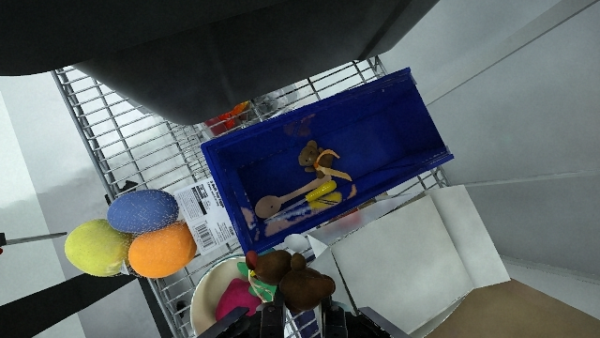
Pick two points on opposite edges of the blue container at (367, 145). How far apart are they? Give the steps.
Real size ≈ 13.4 cm
Edges: (307, 104), (350, 209)
Size in pixels = sqrt((350 - 307)^2 + (209 - 104)^2) = 113 px
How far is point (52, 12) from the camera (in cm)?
11.0
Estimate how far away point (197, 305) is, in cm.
31.1
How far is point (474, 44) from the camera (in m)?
0.827
